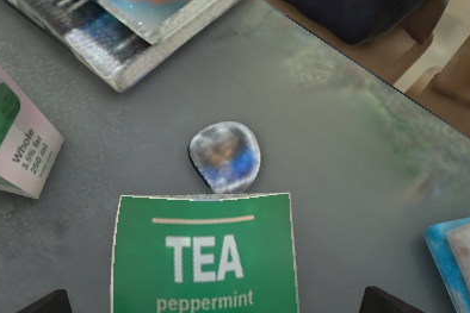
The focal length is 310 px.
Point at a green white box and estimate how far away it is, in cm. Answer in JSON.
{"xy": [187, 273], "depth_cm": 13.9}
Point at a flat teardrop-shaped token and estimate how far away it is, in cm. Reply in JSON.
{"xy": [221, 151], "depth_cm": 24.5}
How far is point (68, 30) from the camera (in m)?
0.26
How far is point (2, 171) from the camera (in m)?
0.19
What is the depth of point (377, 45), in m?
0.69
